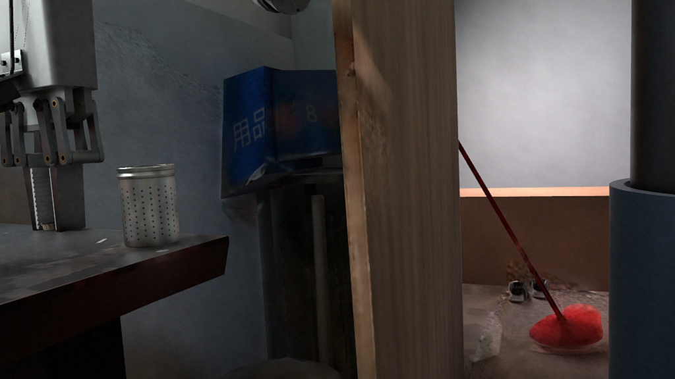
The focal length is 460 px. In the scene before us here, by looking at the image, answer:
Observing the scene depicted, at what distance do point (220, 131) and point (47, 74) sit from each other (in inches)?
37.48

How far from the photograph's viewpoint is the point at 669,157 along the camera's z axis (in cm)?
21.5

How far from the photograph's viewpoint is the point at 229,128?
1.242m

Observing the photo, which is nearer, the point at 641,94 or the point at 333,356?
the point at 641,94

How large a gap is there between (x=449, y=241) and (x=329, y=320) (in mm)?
419

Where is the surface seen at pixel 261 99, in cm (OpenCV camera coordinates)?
(-19.3, -22.9, 117.5)

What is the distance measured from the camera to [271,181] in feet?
4.408

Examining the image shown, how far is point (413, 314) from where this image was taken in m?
0.975

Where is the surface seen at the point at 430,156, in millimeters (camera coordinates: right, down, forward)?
(228, -81, 1133)

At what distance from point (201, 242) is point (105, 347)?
10.0 centimetres

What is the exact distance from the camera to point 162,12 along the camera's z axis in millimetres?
1122

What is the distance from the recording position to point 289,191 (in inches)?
64.58

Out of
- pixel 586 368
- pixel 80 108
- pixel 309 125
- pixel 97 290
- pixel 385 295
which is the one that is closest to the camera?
pixel 97 290

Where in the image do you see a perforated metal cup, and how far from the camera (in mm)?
(156, 197), 304 mm

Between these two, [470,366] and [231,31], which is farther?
[470,366]

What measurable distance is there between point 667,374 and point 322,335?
3.906ft

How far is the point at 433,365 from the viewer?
3.743ft

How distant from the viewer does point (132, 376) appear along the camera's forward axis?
3.290 feet
